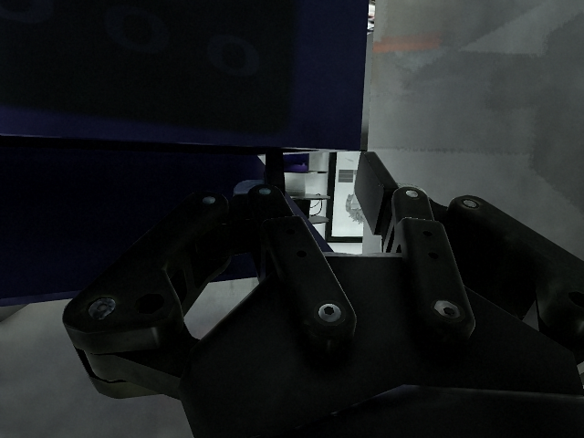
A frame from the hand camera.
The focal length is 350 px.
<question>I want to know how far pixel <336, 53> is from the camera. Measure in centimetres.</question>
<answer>13.2 centimetres</answer>
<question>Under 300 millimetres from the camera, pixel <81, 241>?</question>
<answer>Yes</answer>
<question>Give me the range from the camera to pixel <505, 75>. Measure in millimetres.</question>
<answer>169 millimetres</answer>
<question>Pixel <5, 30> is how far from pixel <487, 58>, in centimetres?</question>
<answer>20.3 centimetres</answer>
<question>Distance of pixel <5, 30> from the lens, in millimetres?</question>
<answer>92 millimetres</answer>
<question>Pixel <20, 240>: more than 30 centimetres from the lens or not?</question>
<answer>No</answer>
